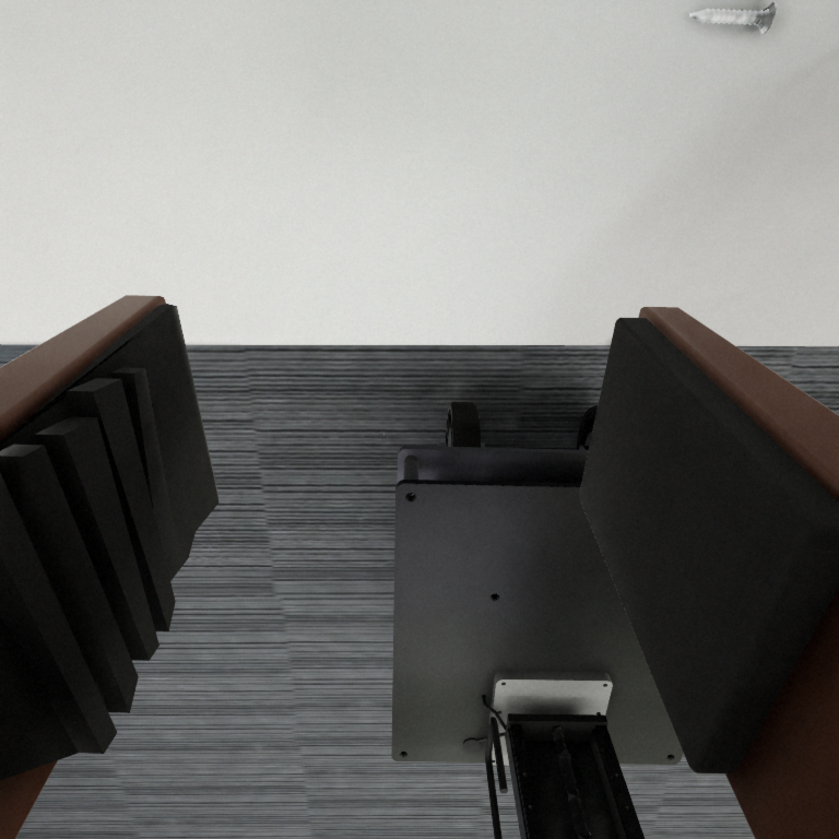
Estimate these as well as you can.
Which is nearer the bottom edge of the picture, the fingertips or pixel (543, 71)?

The fingertips

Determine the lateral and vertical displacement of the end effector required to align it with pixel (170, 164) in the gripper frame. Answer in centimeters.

8.5 centimetres left / 1.2 centimetres up

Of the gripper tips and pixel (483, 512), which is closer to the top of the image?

The gripper tips

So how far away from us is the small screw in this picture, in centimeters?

Approx. 17.7 centimetres

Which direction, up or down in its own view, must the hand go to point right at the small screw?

Up

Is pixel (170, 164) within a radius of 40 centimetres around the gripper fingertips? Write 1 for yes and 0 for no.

1

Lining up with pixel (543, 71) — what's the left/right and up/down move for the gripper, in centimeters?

4.5 centimetres right / 4.0 centimetres up

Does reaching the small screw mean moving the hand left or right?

Right

